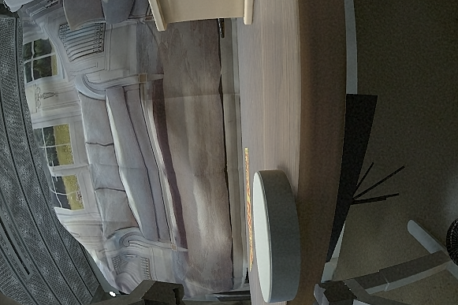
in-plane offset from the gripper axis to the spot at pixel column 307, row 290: Right: 0.041m, then down: 0.035m.
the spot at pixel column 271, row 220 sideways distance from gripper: Right: 0.011m.
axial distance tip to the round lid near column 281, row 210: 0.036m.
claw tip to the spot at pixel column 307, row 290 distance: 0.089m.
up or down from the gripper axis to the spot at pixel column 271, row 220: Up.
